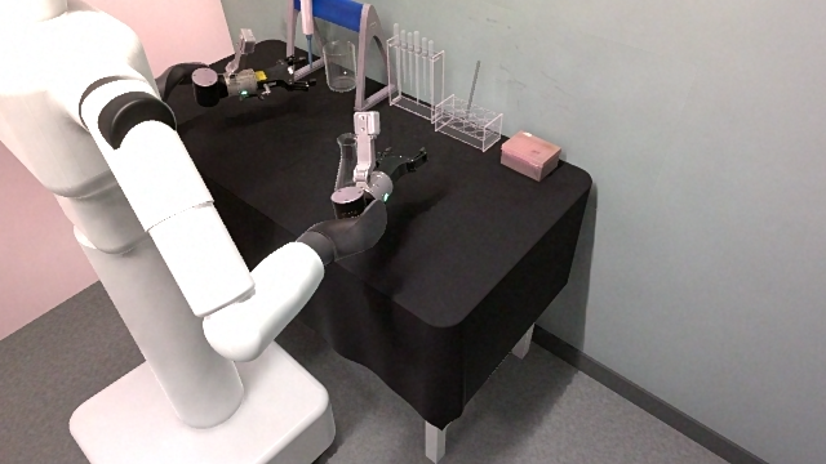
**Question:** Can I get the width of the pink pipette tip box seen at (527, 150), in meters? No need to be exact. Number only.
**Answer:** 0.1

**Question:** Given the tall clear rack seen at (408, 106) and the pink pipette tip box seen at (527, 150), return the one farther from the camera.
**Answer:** tall clear rack

